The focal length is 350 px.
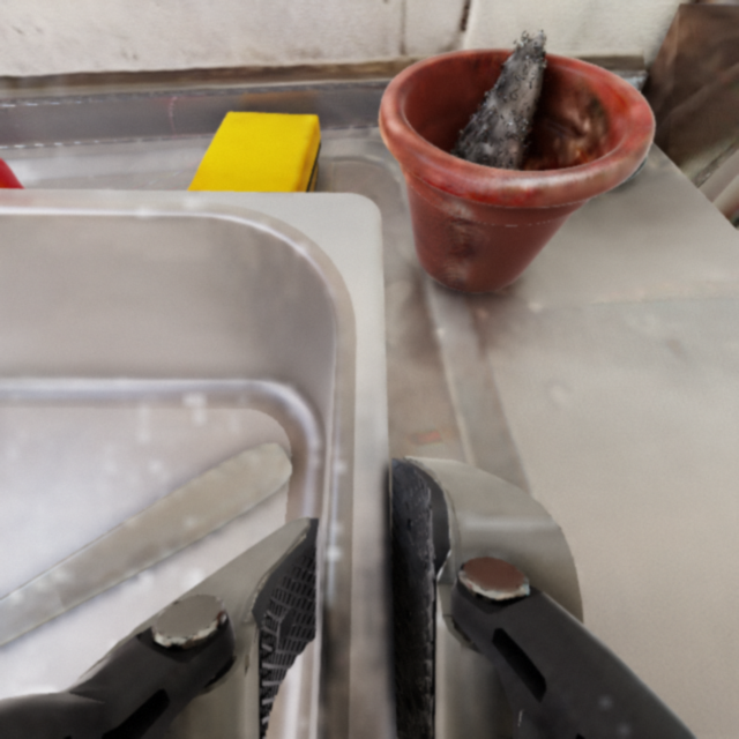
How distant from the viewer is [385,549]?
2.65 inches

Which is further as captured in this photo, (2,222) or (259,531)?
(259,531)

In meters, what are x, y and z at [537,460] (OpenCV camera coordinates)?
(0.084, 0.045, 0.176)

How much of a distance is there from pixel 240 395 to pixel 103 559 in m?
0.09

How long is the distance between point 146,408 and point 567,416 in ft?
0.73

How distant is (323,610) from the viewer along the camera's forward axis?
63 mm

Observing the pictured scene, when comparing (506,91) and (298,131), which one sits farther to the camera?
(298,131)

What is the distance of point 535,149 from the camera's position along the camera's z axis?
21.8 centimetres

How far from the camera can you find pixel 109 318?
0.503 feet

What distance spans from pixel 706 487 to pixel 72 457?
0.31m

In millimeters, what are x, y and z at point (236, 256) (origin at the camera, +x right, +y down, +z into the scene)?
(-48, -41, 127)

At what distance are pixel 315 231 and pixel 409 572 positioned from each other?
9.6 centimetres

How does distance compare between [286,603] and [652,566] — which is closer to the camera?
[286,603]

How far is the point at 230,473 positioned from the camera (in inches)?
6.34

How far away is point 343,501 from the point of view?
71mm

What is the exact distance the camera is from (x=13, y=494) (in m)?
0.16

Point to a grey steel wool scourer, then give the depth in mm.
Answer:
(501, 114), 188 mm

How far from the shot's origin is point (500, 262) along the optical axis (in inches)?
7.79
